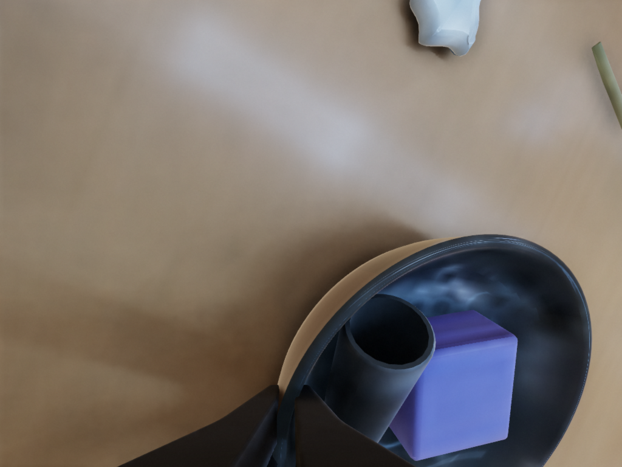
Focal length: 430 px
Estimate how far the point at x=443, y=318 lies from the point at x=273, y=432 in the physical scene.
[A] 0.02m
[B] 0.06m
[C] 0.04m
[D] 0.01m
[B]

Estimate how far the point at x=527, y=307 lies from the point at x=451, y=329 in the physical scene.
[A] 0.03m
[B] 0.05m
[A]

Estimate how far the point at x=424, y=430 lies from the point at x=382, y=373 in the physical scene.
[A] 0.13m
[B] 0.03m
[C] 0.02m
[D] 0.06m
[B]

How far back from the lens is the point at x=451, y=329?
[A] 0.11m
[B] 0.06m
[A]

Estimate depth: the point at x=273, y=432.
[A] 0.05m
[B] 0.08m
[B]

